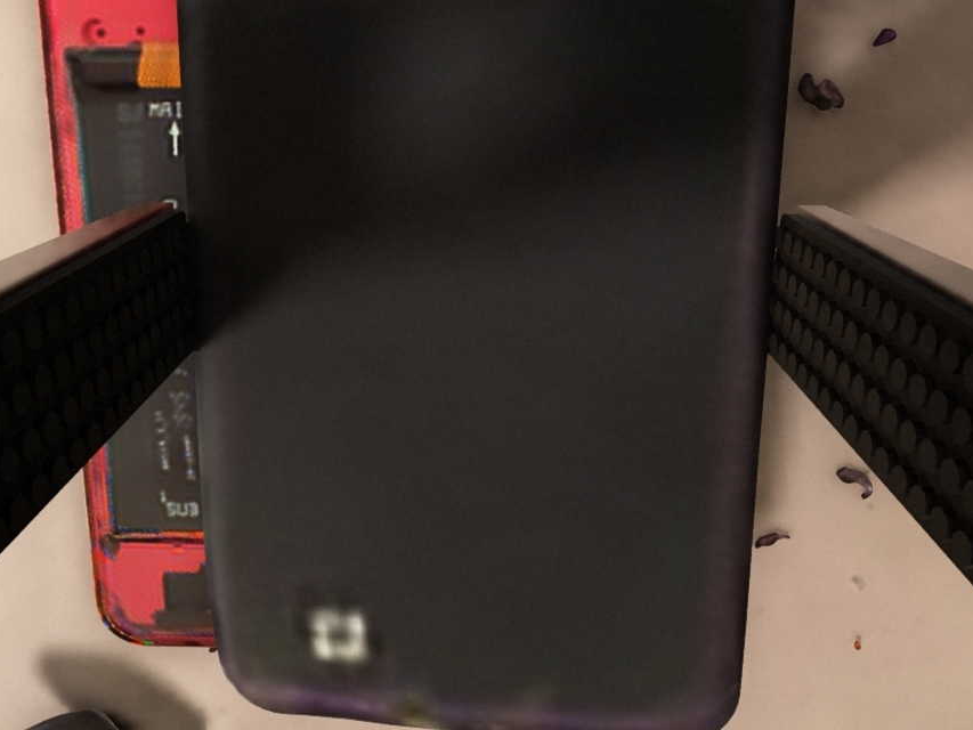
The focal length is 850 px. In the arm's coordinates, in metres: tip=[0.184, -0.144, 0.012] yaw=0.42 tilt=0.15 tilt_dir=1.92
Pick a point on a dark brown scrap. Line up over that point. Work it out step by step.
Dark brown scrap: at (821, 94)
Where the gripper would land: (481, 247)
Offset right in the picture ≈ 0.063 m
Offset up in the picture ≈ 0.028 m
Picture right, in the arm's axes = (cos(yaw), sin(yaw)) = (cos(0.42), sin(0.42)) = (0.913, 0.408)
Picture up, in the arm's axes = (-sin(yaw), cos(yaw)) = (-0.408, 0.913)
Move = offset right × picture right + offset up × picture up = 0.063 × (0.913, 0.408) + 0.028 × (-0.408, 0.913) = (0.046, 0.051) m
Goal = tip + move = (0.184, -0.144) + (0.046, 0.051) = (0.230, -0.093) m
Length of the move = √(0.046² + 0.051²) = 0.069 m
Lined up to begin with (within 0.02 m)? 0.069 ≥ 0.02, so no
